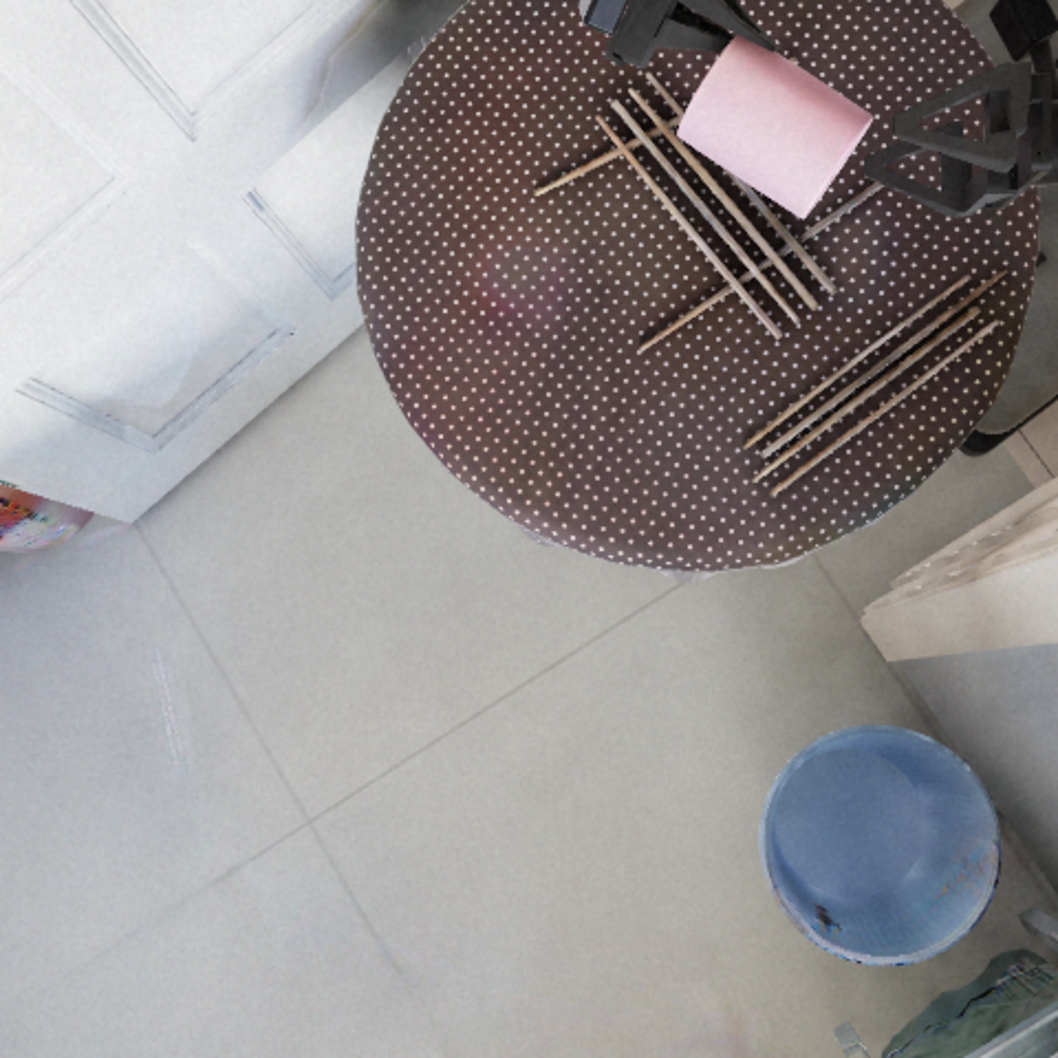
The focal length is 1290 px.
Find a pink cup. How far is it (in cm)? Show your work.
Location: (794, 115)
Edge pixels: (705, 79), (840, 169)
Size in the image = sqrt((840 - 705)^2 + (169 - 79)^2) = 162 px
True size: about 11.0 cm
Distance = focal length * true size / size in the image = 1290 * 11.0 / 162 = 87.6 cm
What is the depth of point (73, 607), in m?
1.910
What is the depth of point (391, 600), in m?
1.852
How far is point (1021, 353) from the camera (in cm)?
158.3
